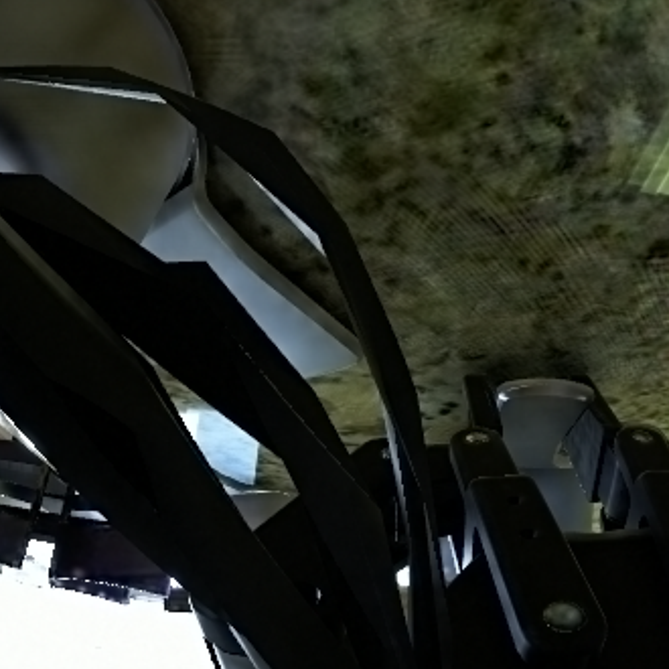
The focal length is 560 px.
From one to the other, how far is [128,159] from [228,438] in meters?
0.156

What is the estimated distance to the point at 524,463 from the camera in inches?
6.88

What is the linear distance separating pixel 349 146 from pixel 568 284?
0.060 m

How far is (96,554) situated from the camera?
1.582 meters

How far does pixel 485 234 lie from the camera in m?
0.108

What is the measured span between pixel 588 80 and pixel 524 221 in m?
0.034

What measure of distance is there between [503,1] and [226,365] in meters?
0.072

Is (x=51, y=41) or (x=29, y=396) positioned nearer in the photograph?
(x=29, y=396)

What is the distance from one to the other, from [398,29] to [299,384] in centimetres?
6.8

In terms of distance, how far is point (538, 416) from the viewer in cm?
13.8

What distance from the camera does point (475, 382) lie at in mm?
149

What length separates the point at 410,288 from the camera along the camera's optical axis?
12.6 cm

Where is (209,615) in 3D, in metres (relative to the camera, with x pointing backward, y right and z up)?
(-0.072, -0.019, -0.040)

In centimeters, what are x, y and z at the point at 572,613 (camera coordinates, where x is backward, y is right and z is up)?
(-5.9, 2.9, -3.5)

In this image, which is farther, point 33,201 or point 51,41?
point 51,41

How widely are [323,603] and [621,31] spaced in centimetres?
9.5

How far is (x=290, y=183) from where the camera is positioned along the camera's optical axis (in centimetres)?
3.8

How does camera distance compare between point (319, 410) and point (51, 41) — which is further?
point (51, 41)

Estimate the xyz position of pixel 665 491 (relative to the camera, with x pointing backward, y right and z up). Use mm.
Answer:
(-82, 57, -27)

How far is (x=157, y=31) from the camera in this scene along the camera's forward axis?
7.1 centimetres

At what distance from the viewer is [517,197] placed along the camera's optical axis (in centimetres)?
9.9
